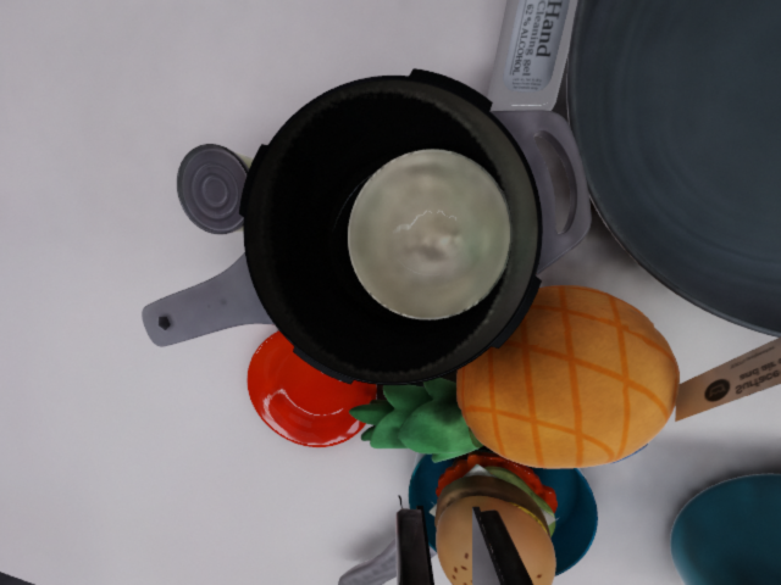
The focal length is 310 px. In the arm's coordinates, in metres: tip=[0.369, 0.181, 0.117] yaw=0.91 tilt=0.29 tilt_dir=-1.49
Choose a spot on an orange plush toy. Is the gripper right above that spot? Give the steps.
Orange plush toy: pixel (593, 397)
Spot straight below the gripper: (454, 352)
Offset right in the picture ≈ 0.052 m
Offset up in the picture ≈ 0.021 m (measured in the arm's xy plane; from this camera angle, the point appears below the landing spot)
Picture right, in the arm's axes = (cos(yaw), sin(yaw)) = (cos(0.91), sin(0.91)) = (0.614, 0.790)
Picture up, in the arm's axes = (-sin(yaw), cos(yaw)) = (-0.790, 0.614)
Move = offset right · picture right + offset up · picture up = 0.052 · (0.614, 0.790) + 0.021 · (-0.790, 0.614) = (0.015, 0.054) m
Target = tip + move = (0.369, 0.181) + (0.015, 0.054) = (0.384, 0.235) m
Distance to move = √(0.015² + 0.054²) = 0.056 m
Lined up (within 0.02 m)? 0.056 ≥ 0.02, so no
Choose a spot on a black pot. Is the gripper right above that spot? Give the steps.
Black pot: pixel (284, 207)
Spot straight below the gripper: (454, 352)
Offset right in the picture ≈ -0.082 m
Offset up in the picture ≈ 0.093 m
Picture right, in the arm's axes = (cos(yaw), sin(yaw)) = (cos(0.91), sin(0.91)) = (0.614, 0.790)
Picture up, in the arm's axes = (-sin(yaw), cos(yaw)) = (-0.790, 0.614)
Move = offset right · picture right + offset up · picture up = -0.082 · (0.614, 0.790) + 0.093 · (-0.790, 0.614) = (-0.124, -0.008) m
Target = tip + move = (0.369, 0.181) + (-0.124, -0.008) = (0.245, 0.173) m
Distance to move = √((-0.124)² + (-0.008)²) = 0.124 m
Lined up (within 0.02 m)? 0.124 ≥ 0.02, so no
